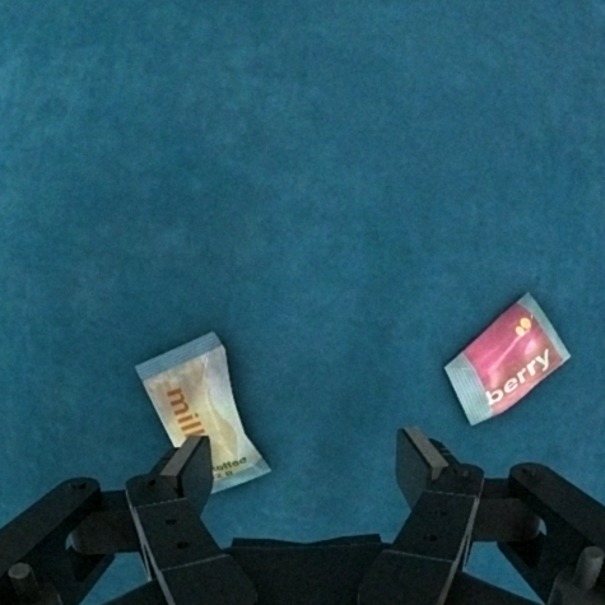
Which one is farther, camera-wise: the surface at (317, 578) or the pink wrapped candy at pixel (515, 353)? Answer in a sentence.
From the camera's viewpoint, the farther of the surface at (317, 578) and the pink wrapped candy at pixel (515, 353) is the pink wrapped candy at pixel (515, 353).
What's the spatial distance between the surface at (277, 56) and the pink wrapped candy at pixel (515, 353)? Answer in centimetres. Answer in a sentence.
The distance from the surface at (277, 56) to the pink wrapped candy at pixel (515, 353) is 18.0 cm.
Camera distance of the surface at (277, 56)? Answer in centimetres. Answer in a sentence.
Measured from the camera, the surface at (277, 56) is 17.8 cm away.
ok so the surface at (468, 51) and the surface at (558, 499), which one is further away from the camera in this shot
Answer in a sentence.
For the surface at (468, 51) versus the surface at (558, 499), the deeper object is the surface at (468, 51).
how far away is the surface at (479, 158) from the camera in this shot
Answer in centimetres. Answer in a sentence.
The estimated depth of the surface at (479, 158) from the camera is 18.1 cm.
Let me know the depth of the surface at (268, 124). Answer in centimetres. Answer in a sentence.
The scene depth at the surface at (268, 124) is 18.0 cm.
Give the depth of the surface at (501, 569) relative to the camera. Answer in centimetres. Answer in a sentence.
Looking through the camera, the surface at (501, 569) is about 19.4 cm away.
